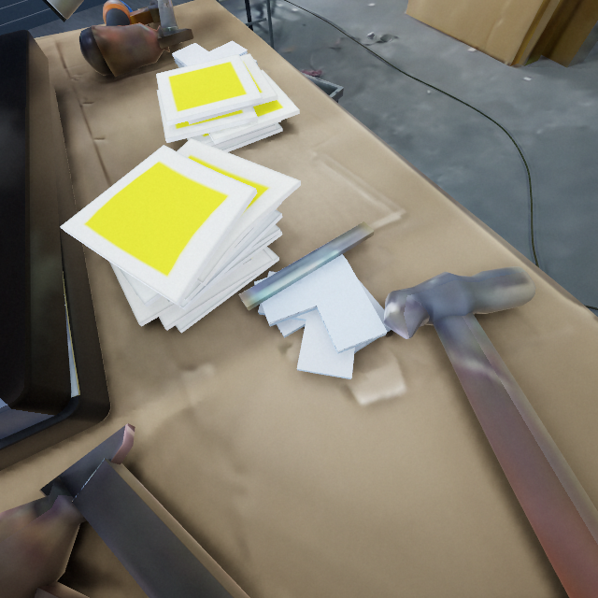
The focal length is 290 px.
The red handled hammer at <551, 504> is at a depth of 14.7 centimetres.
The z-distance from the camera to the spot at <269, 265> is 25.3 centimetres.
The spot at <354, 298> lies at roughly 22.0 centimetres from the camera.
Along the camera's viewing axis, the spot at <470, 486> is 17.4 centimetres out.
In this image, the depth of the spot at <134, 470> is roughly 18.8 centimetres.
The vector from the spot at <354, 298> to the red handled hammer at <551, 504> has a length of 15.2 centimetres.
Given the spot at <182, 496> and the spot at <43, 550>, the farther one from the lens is the spot at <182, 496>.
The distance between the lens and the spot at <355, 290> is 22.3 centimetres.
